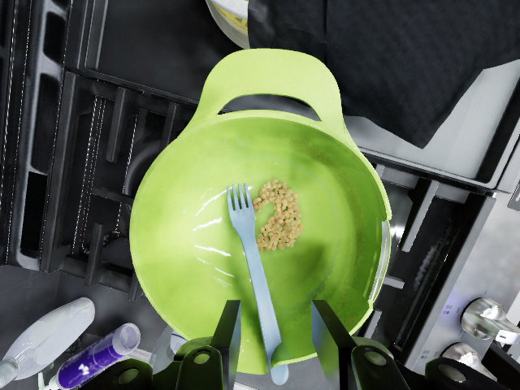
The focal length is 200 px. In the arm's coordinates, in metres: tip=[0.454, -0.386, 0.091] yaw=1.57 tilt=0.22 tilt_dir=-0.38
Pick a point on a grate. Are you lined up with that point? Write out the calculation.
Grate: pixel (80, 93)
Where the gripper would land: (276, 239)
Offset right in the picture ≈ -0.224 m
Offset up in the picture ≈ 0.160 m
Picture right, in the arm's axes = (cos(yaw), sin(yaw)) = (cos(1.57), sin(1.57)) = (0.001, 1.000)
Picture up, in the arm's axes = (-sin(yaw), cos(yaw)) = (-1.000, 0.001)
Move = offset right × picture right + offset up × picture up = -0.224 × (0.001, 1.000) + 0.160 × (-1.000, 0.001) = (-0.160, -0.224) m
New position = tip + move = (0.454, -0.386) + (-0.160, -0.224) = (0.294, -0.610) m
Distance to move = √((-0.160)² + (-0.224)²) = 0.275 m
Lined up (within 0.02 m)? 0.275 ≥ 0.02, so no
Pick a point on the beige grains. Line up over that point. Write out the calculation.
Beige grains: pixel (268, 195)
Where the gripper would land: (276, 239)
Offset right in the picture ≈ -0.009 m
Offset up in the picture ≈ 0.049 m
Picture right, in the arm's axes = (cos(yaw), sin(yaw)) = (cos(1.57), sin(1.57)) = (0.001, 1.000)
Picture up, in the arm's axes = (-sin(yaw), cos(yaw)) = (-1.000, 0.001)
Move = offset right × picture right + offset up × picture up = -0.009 × (0.001, 1.000) + 0.049 × (-1.000, 0.001) = (-0.049, -0.009) m
New position = tip + move = (0.454, -0.386) + (-0.049, -0.009) = (0.405, -0.395) m
Distance to move = √((-0.049)² + (-0.009)²) = 0.050 m
Lined up before moving (within 0.02 m)? 0.050 ≥ 0.02, so no
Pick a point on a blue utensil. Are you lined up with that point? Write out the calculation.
Blue utensil: pixel (268, 327)
Where the gripper would land: (276, 239)
Offset right in the picture ≈ -0.006 m
Offset up in the picture ≈ -0.057 m
Picture right, in the arm's axes = (cos(yaw), sin(yaw)) = (cos(1.57), sin(1.57)) = (0.001, 1.000)
Picture up, in the arm's axes = (-sin(yaw), cos(yaw)) = (-1.000, 0.001)
Move = offset right × picture right + offset up × picture up = -0.006 × (0.001, 1.000) + (-0.057) × (-1.000, 0.001) = (0.057, -0.006) m
New position = tip + move = (0.454, -0.386) + (0.057, -0.006) = (0.511, -0.392) m
Distance to move = √(0.057² + (-0.006)²) = 0.057 m
Lined up (within 0.02 m)? 0.057 ≥ 0.02, so no
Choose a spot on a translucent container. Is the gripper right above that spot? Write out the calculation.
Translucent container: pixel (58, 339)
Where the gripper would land: (276, 239)
Offset right in the picture ≈ -0.344 m
Offset up in the picture ≈ -0.194 m
Picture right, in the arm's axes = (cos(yaw), sin(yaw)) = (cos(1.57), sin(1.57)) = (0.001, 1.000)
Picture up, in the arm's axes = (-sin(yaw), cos(yaw)) = (-1.000, 0.001)
Move = offset right × picture right + offset up × picture up = -0.344 × (0.001, 1.000) + (-0.194) × (-1.000, 0.001) = (0.194, -0.344) m
New position = tip + move = (0.454, -0.386) + (0.194, -0.344) = (0.648, -0.730) m
Distance to move = √(0.194² + (-0.344)²) = 0.395 m
Lined up (within 0.02 m)? 0.395 ≥ 0.02, so no
